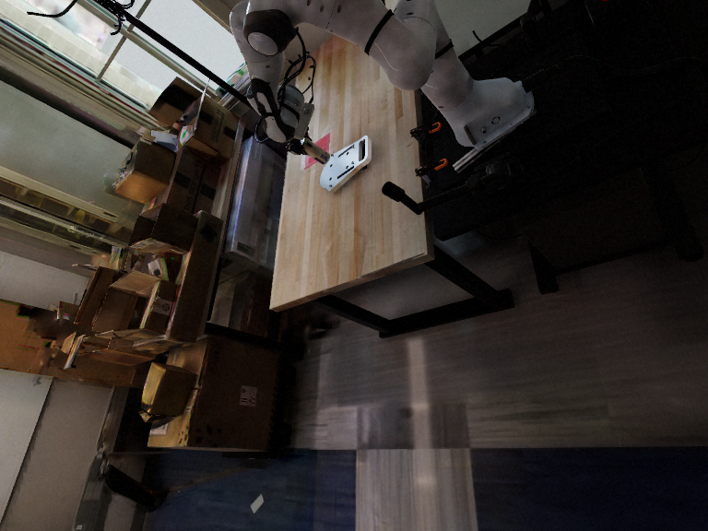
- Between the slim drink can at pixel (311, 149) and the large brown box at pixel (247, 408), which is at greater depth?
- The large brown box
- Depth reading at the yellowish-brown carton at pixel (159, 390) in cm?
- About 193 cm
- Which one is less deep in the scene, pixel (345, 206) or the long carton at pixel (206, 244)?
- Pixel (345, 206)
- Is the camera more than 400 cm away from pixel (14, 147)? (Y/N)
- N
